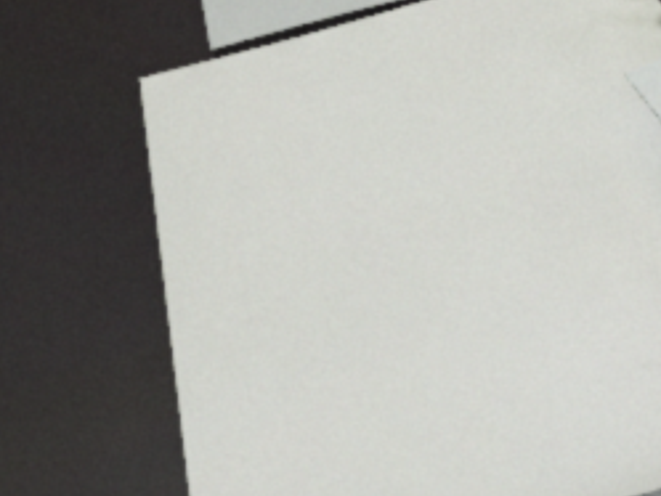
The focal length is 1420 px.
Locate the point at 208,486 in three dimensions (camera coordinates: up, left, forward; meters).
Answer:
(-0.051, 0.025, 0.311)

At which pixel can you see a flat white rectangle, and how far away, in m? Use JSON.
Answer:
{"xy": [394, 287], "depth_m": 0.331}

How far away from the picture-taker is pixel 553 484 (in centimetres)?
29.1

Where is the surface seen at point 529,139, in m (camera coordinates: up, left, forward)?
(0.027, -0.049, 0.351)

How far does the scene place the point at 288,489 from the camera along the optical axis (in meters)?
0.305

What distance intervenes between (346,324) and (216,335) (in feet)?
0.101

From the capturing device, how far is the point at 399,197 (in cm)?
34.8

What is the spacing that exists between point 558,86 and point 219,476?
13.1 cm

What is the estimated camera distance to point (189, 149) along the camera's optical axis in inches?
14.81

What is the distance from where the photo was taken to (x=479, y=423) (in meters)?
0.304

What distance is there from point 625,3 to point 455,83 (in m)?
0.052

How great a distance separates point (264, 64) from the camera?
0.391m

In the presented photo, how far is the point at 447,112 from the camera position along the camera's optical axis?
1.190 feet

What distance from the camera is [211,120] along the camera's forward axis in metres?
0.381

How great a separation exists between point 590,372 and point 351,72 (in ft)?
0.385
